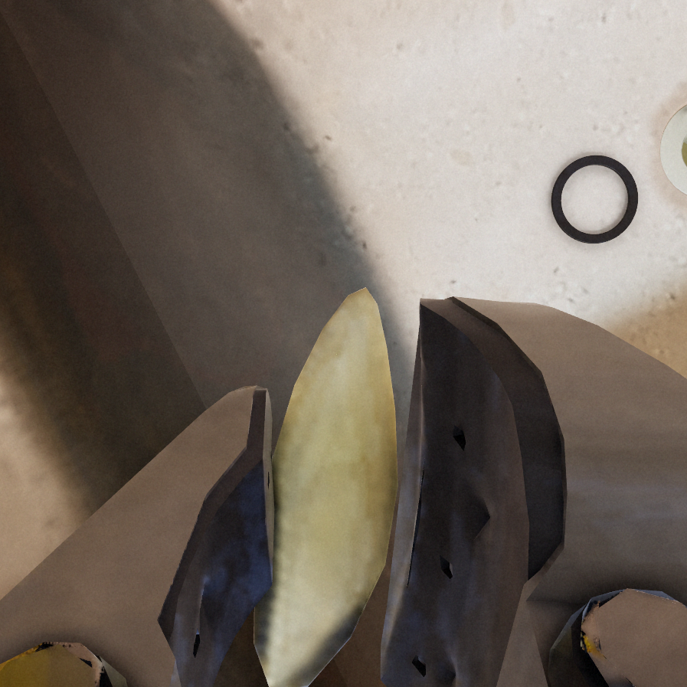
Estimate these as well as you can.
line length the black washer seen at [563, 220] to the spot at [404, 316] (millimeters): 110
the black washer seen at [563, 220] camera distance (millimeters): 361
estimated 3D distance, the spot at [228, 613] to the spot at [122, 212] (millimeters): 110
